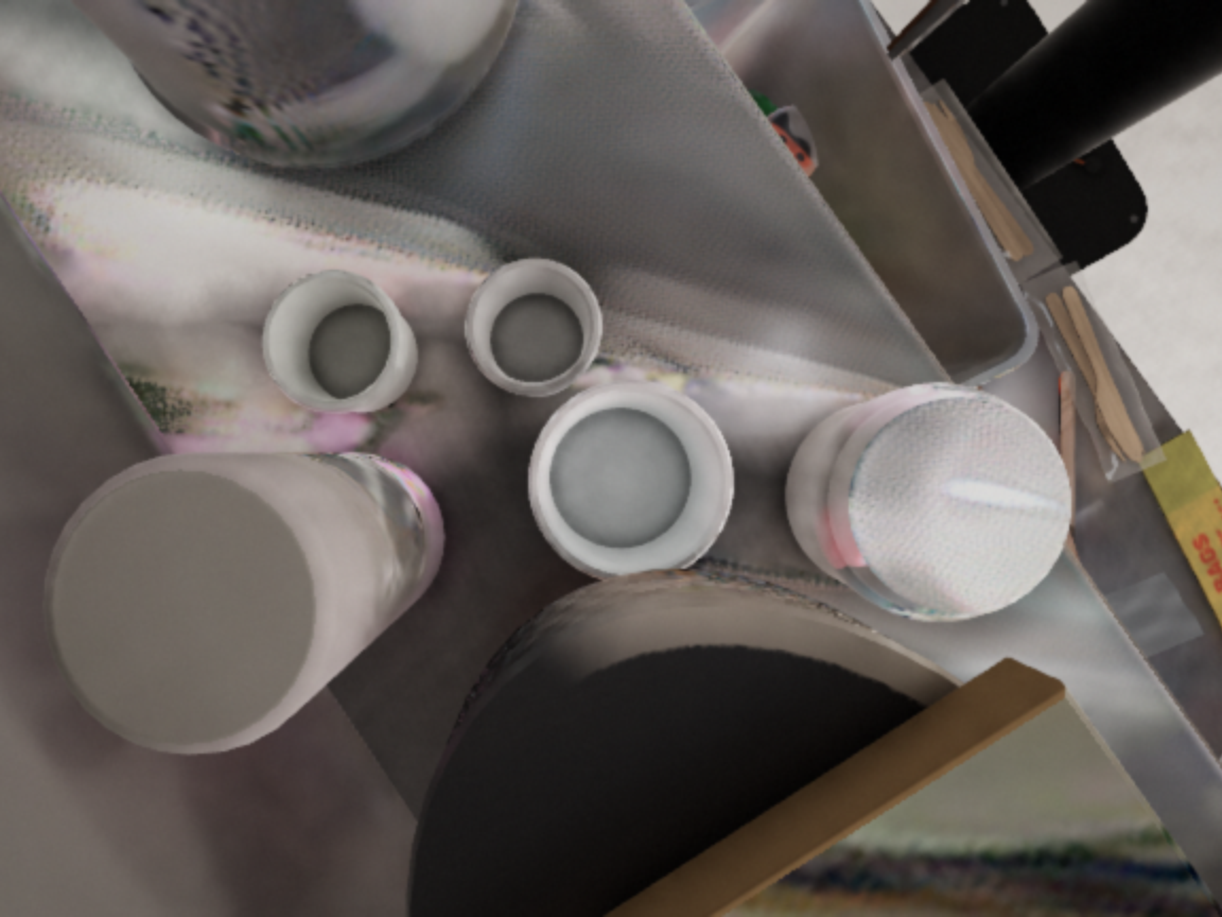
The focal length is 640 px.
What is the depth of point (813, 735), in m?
0.157
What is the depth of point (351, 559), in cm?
16.4
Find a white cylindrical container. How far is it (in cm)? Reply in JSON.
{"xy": [964, 508], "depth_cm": 21.7}
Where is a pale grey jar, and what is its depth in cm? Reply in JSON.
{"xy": [170, 606], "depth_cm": 15.0}
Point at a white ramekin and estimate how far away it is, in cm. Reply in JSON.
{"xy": [637, 504], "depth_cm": 26.8}
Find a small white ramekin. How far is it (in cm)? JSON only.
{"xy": [537, 349], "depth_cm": 27.1}
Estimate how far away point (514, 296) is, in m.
0.267
